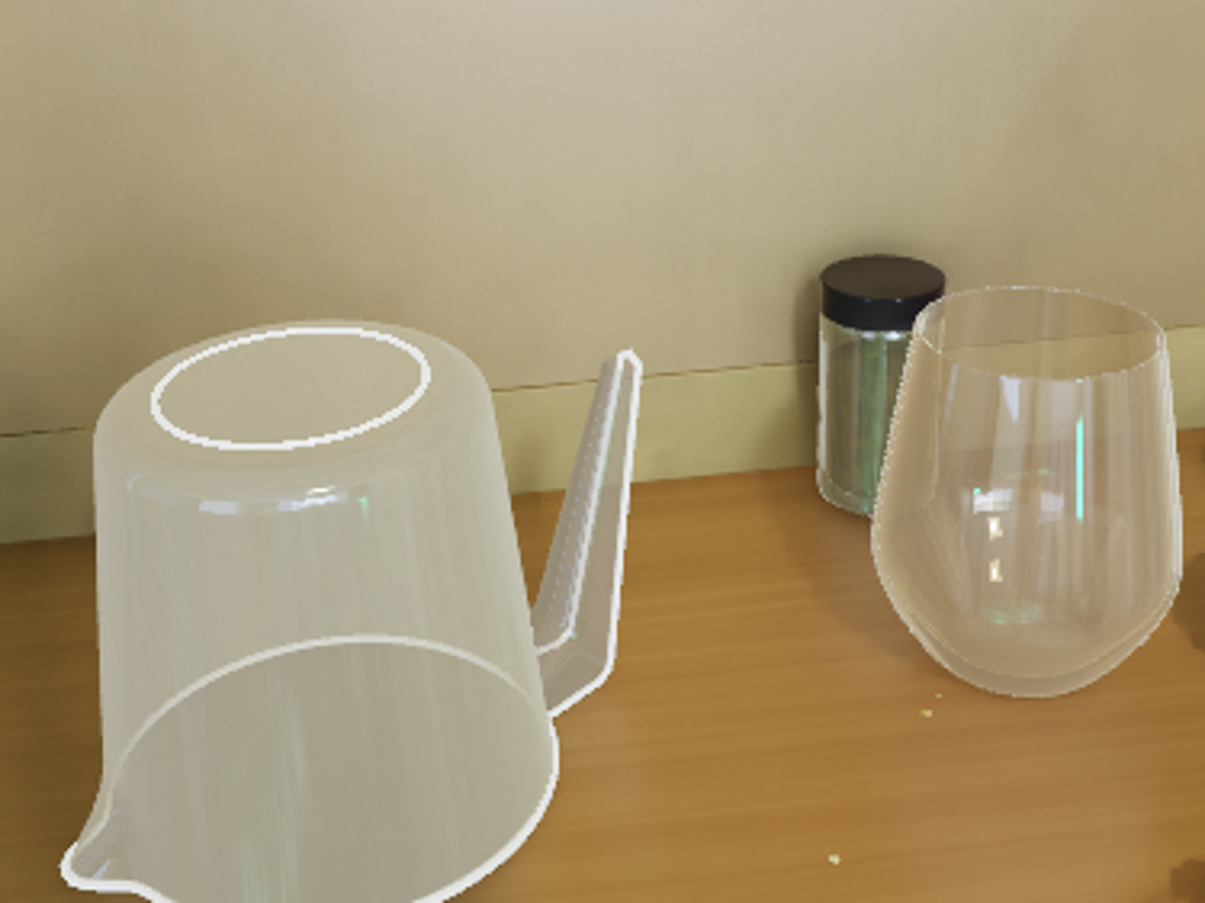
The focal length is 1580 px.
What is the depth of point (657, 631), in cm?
51.5
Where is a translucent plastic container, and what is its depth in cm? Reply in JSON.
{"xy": [361, 586], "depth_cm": 37.8}
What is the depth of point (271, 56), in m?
0.547
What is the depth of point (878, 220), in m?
0.585
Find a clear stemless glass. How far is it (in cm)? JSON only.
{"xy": [1084, 528], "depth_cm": 42.9}
